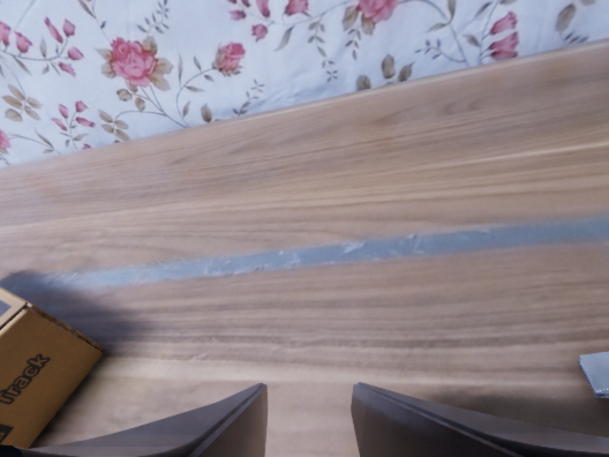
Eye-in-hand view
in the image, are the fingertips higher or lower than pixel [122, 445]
Higher.

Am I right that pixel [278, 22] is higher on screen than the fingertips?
Yes.

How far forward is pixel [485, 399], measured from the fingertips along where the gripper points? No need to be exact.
4 cm.

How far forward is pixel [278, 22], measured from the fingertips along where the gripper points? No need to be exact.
37 cm.

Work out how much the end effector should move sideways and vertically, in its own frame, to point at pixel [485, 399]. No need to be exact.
9 cm right / 5 cm down.

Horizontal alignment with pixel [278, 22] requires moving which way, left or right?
Left.

